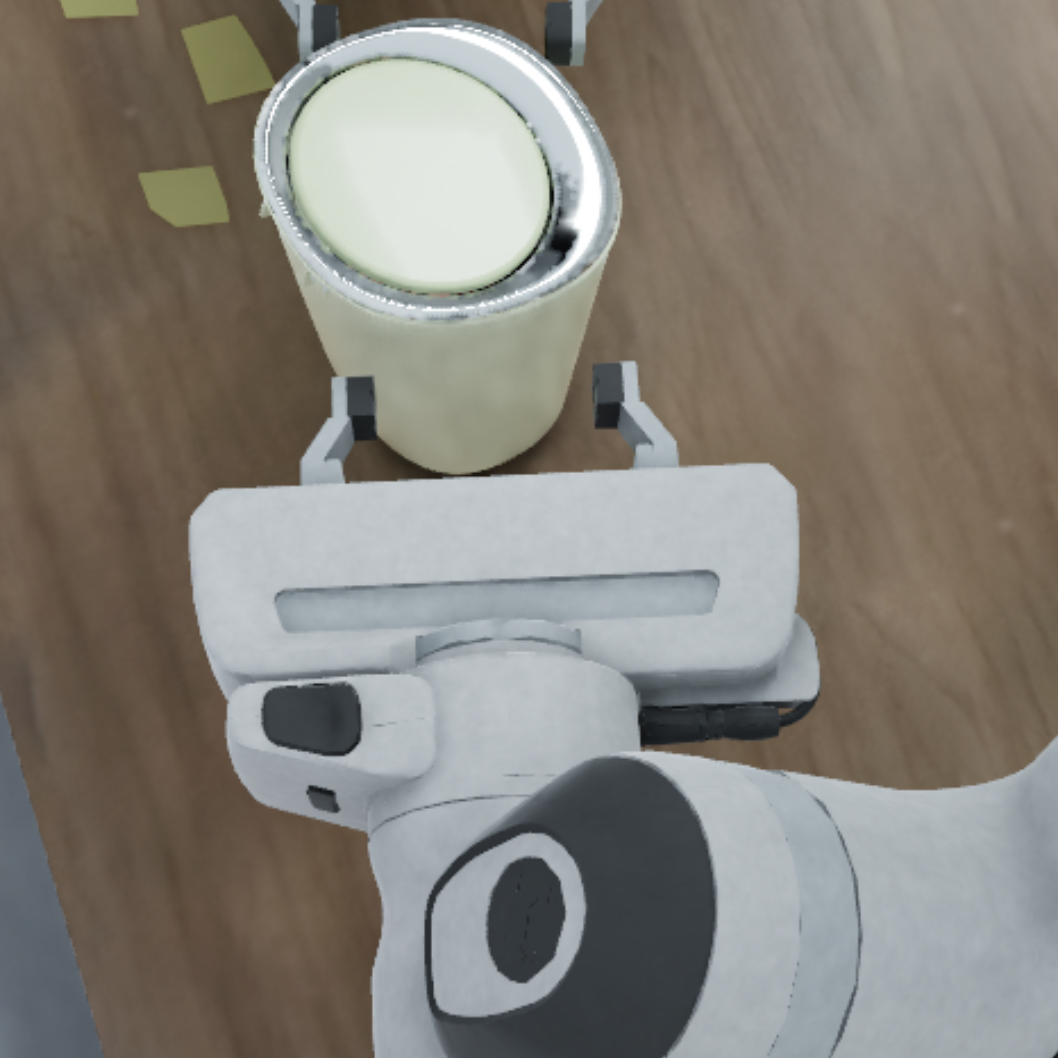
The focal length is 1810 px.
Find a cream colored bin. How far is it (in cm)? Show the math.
Position in the image: (437, 110)
Opposite edges: (306, 305), (612, 159)
Size in the image = sqrt((612 - 306)^2 + (305 - 159)^2) = 339 px
Actual size: about 12.1 cm
Distance = focal length * actual size / size in the image = 1810 * 12.1 / 339 = 64.6 cm
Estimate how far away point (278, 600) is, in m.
0.59
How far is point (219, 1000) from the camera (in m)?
0.73
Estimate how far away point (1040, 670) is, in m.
0.75
